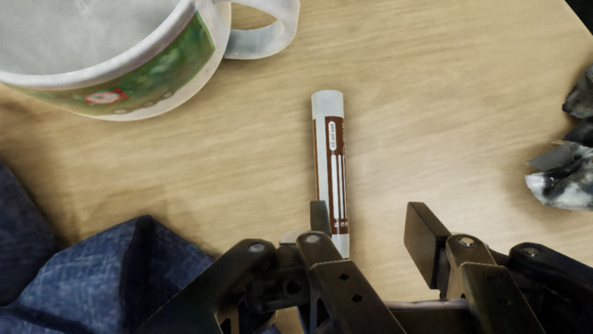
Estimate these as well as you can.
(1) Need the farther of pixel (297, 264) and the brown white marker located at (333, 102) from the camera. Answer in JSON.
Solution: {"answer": "brown white marker located at (333, 102)"}
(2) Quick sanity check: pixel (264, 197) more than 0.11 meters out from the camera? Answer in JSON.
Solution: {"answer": true}
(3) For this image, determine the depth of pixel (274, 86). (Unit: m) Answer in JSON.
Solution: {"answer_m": 0.220}
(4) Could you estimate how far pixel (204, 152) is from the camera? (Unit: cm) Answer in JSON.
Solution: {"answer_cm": 21.4}
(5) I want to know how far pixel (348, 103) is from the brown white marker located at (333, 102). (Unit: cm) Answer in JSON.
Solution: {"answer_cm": 2.2}
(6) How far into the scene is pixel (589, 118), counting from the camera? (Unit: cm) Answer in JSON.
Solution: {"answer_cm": 20.8}
